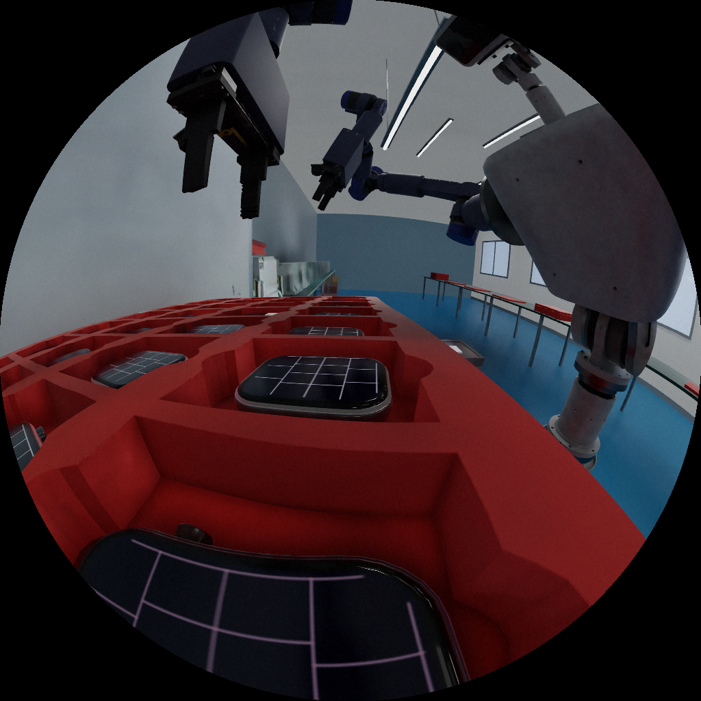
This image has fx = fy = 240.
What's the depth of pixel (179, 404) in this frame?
Looks like 4.4 centimeters.
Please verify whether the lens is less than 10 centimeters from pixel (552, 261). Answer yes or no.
no
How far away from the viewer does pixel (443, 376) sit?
Roughly 6.3 centimeters.
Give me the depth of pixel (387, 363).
It's about 10.7 centimeters away.
